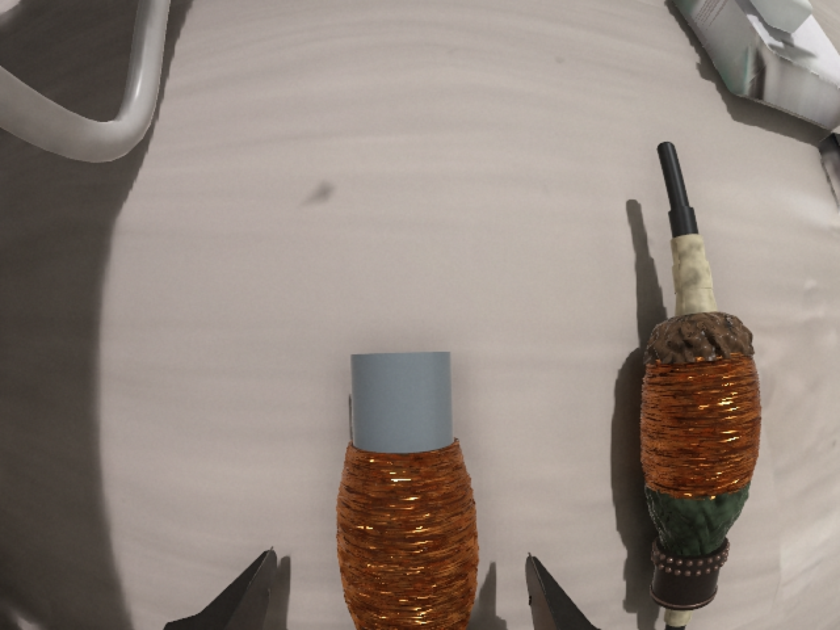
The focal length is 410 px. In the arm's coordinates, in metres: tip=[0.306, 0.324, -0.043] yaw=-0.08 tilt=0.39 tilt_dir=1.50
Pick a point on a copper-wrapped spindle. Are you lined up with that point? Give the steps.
Copper-wrapped spindle: at (698, 370)
Where the gripper would land: (401, 536)
Error right in the image ~ 0.077 m
Error up in the image ~ 0.045 m
Image right, in the arm's axes = (cos(yaw), sin(yaw)) = (cos(-0.08), sin(-0.08)) = (0.997, -0.080)
Image up, in the arm's axes = (-sin(yaw), cos(yaw)) = (0.080, 0.997)
Move = error right * image right + error up * image up = 0.077 * (0.997, -0.080) + 0.045 * (0.080, 0.997) = (0.080, 0.039) m
New position = tip + move = (0.306, 0.324) + (0.080, 0.039) = (0.386, 0.363) m
Length of the move = sqrt(0.080**2 + 0.039**2) = 0.089 m
Lined up (within 0.02 m)? 0.089 >= 0.02, so no
